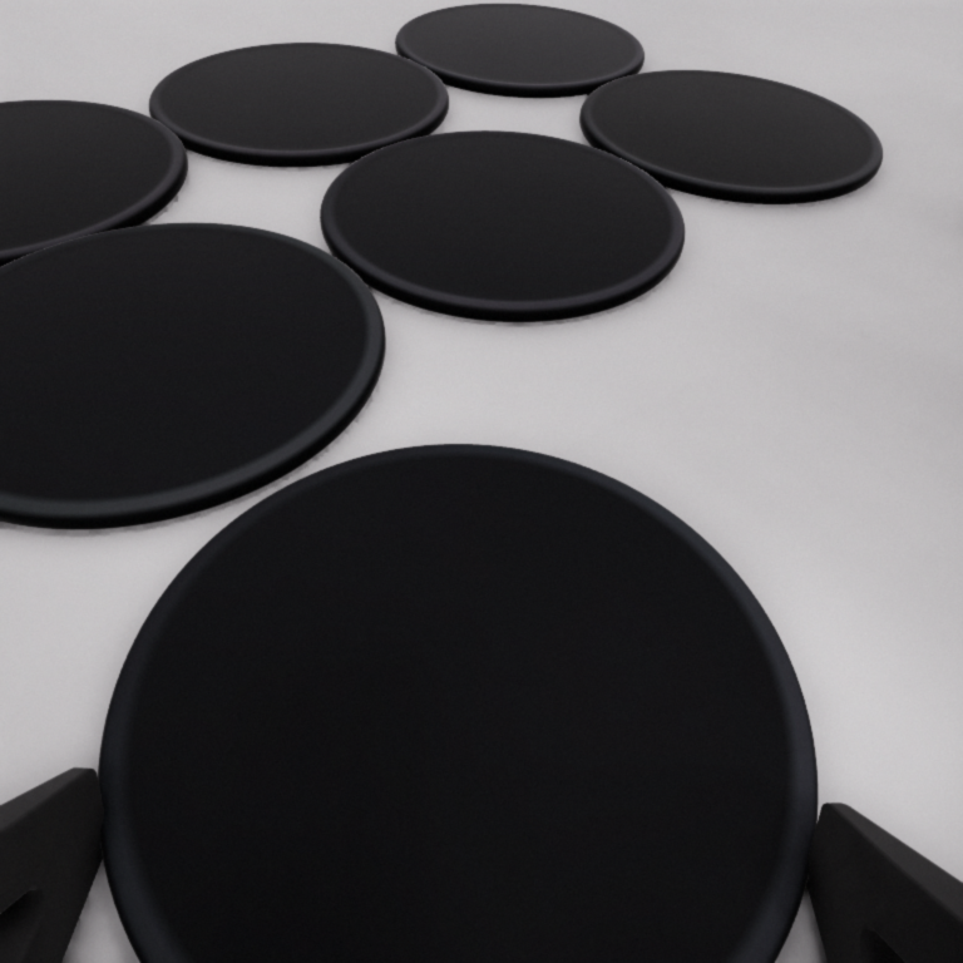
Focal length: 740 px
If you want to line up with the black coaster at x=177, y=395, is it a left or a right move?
left
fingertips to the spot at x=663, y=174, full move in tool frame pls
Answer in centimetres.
right by 6.1 / up by 8.9 / forward by 19.2
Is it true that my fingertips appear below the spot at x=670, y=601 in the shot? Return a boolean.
True
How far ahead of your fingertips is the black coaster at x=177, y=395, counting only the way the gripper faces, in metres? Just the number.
0.080
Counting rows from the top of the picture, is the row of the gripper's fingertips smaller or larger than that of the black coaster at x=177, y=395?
Larger
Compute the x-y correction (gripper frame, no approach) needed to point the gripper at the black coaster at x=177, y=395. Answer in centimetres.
left by 6.6 / up by 4.0
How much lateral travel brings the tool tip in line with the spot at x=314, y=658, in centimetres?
left by 2.5
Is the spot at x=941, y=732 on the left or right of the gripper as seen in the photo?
right
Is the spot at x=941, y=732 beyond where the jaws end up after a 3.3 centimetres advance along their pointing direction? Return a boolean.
False
